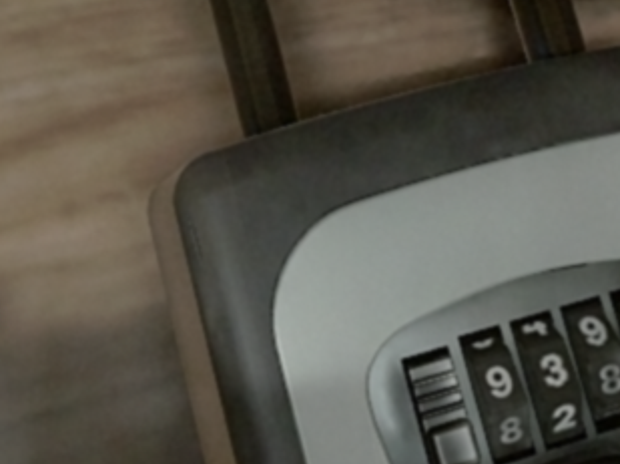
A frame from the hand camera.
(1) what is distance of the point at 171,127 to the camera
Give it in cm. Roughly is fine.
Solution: 15 cm from the camera.
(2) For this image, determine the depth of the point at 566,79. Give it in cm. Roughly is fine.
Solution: I'd estimate 12 cm.
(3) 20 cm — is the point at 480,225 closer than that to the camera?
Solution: yep
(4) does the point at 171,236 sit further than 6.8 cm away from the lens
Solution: yep
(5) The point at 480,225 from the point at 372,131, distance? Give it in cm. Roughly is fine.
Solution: About 2 cm.
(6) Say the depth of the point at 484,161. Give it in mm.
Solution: That's 119 mm.
